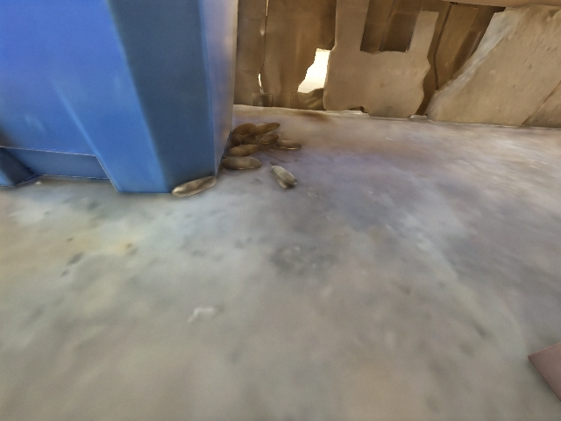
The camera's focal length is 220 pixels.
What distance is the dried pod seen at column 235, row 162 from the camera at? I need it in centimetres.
Measured from the camera, the dried pod seen at column 235, row 162 is 27.0 cm away.
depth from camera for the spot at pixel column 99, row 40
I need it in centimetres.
The camera is separated from the spot at pixel column 99, row 40 by 13.7 cm.
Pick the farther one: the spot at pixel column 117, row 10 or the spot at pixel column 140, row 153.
Of the spot at pixel column 117, row 10 and the spot at pixel column 140, row 153, the one with the larger depth is the spot at pixel column 140, row 153.
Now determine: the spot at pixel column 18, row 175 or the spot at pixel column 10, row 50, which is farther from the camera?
Of the spot at pixel column 18, row 175 and the spot at pixel column 10, row 50, the one sitting further away is the spot at pixel column 18, row 175.
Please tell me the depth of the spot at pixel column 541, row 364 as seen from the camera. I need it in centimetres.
The spot at pixel column 541, row 364 sits 12.7 cm from the camera.
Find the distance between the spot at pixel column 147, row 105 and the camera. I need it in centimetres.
The z-distance from the camera to the spot at pixel column 147, row 105 is 16.8 cm.
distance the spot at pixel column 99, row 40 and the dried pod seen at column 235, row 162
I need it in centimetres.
The distance separating the spot at pixel column 99, row 40 and the dried pod seen at column 235, row 162 is roughly 15.2 cm.
